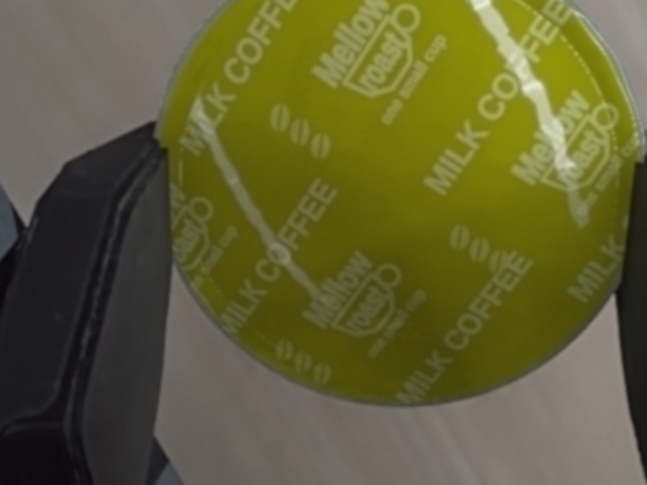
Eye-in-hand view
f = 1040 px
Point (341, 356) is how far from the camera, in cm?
Roughly 11.9 centimetres.
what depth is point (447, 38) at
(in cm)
That's 10.4 centimetres.
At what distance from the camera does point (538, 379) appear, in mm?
Close to 226 millimetres.
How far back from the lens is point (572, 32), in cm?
Depth: 10.4 centimetres.
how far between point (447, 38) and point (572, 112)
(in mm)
I get 15 millimetres.
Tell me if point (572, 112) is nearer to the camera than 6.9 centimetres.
no
